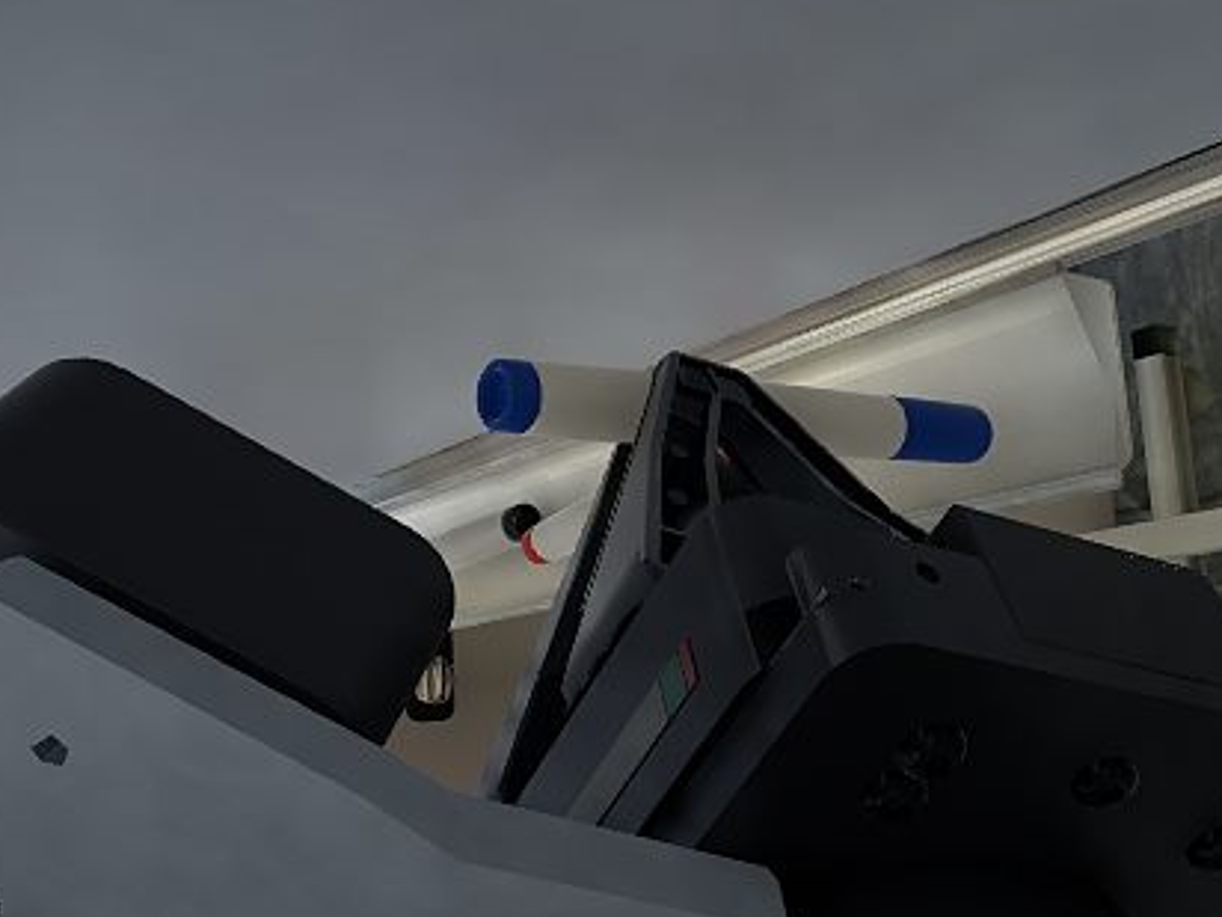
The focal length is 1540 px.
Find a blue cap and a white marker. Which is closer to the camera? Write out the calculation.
Blue cap: pixel (974, 437), depth ≈ 26.5 cm
White marker: pixel (559, 393), depth ≈ 21.2 cm
Comparison: 21.2 < 26.5
Closer to the camera: white marker
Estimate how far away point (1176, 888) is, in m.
0.151
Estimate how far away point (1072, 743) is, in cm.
13.1
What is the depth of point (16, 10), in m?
0.170
